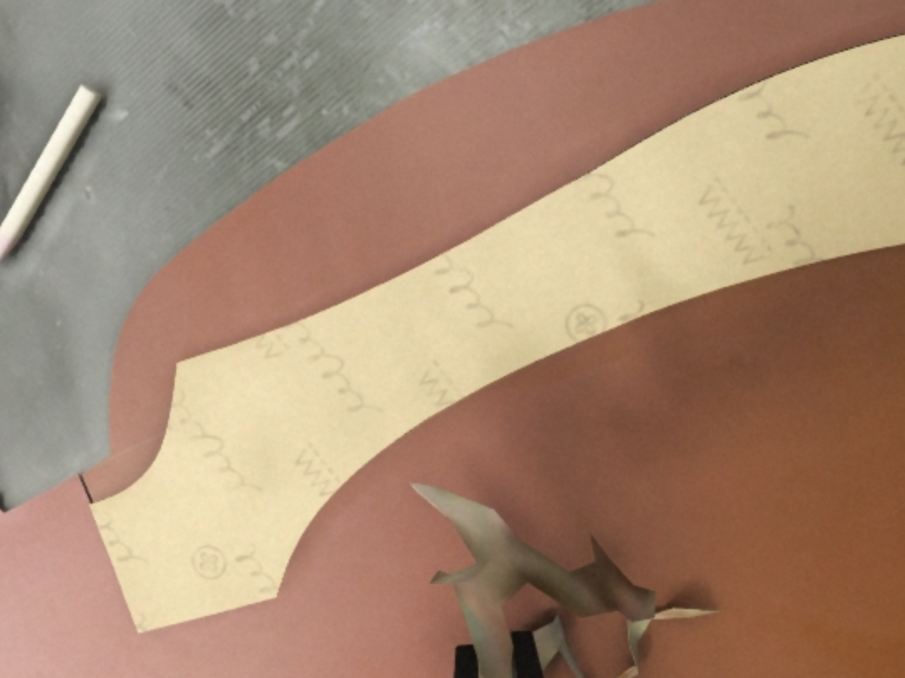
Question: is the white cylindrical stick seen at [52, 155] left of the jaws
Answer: yes

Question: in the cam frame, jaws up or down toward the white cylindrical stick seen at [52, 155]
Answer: up

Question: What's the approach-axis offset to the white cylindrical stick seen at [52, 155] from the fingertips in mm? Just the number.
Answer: 62

